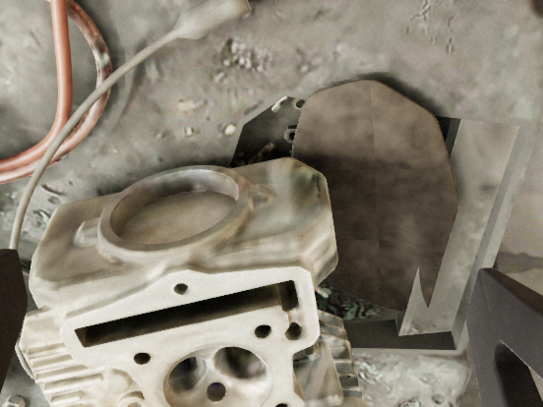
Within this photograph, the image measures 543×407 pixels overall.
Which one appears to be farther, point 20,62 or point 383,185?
point 383,185

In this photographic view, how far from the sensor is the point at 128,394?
26.6cm

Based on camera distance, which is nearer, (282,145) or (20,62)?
(20,62)

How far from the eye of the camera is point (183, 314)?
0.822 feet

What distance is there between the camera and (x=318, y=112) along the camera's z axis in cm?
27.4

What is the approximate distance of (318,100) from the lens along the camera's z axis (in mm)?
270

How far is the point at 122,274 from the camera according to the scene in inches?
9.25

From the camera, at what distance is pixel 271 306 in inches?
9.66

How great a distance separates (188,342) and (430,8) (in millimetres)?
175

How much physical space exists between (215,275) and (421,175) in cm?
12.2

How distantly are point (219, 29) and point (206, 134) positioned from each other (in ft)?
0.17

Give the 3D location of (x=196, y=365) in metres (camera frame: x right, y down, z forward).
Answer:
(-0.036, 0.077, 0.284)

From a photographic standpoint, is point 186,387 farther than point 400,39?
Yes

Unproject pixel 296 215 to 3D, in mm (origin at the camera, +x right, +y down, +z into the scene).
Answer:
(11, 5, 247)

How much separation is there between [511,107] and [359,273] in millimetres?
132

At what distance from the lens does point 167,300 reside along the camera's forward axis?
9.30 inches

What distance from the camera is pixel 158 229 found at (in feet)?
0.88
